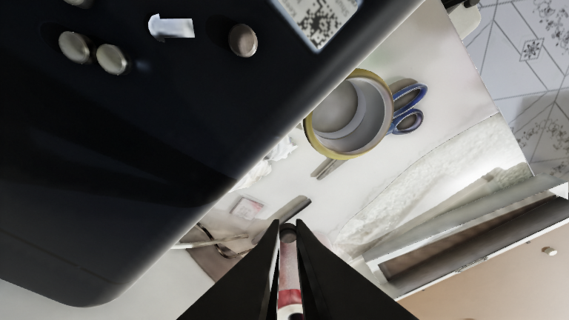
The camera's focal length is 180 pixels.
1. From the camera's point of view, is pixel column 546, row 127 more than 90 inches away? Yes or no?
no
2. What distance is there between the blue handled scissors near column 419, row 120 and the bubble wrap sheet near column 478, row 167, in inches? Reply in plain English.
Just about 5.4 inches.
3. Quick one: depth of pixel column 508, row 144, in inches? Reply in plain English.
10.8 inches, roughly.
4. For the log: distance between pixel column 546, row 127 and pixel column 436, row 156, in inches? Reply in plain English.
~62.0 inches
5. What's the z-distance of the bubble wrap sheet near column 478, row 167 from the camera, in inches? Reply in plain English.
It's about 11.3 inches away.
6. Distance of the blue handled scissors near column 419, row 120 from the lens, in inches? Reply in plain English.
Close to 9.9 inches.
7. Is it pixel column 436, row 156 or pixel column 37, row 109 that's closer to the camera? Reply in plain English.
Pretty sure it's pixel column 37, row 109.
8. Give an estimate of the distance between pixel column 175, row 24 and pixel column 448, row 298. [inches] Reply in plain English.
Roughly 20.7 inches in a straight line.
